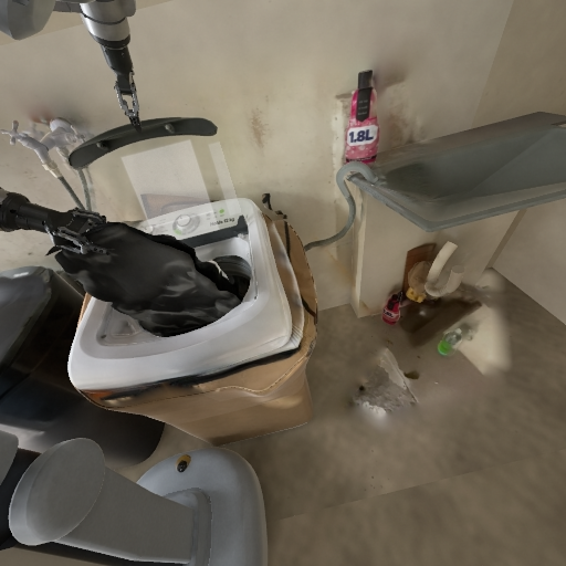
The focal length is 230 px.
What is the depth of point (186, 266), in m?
0.523
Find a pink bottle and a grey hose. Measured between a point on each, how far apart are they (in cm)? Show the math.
Pink bottle: pixel (364, 137), depth ≈ 80.3 cm
Grey hose: pixel (349, 223), depth ≈ 94.3 cm
Difference across the image ≈ 26.3 cm
Depth difference = 94.3 − 80.3 = 14.0 cm
Straight-line distance = √(difference across the image² + depth difference²) = √(26.3² + 14.0²) = 29.8 cm
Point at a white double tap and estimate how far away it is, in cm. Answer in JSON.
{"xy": [56, 138], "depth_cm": 68.4}
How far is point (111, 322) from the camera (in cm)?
68.2
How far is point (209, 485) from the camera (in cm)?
88.5
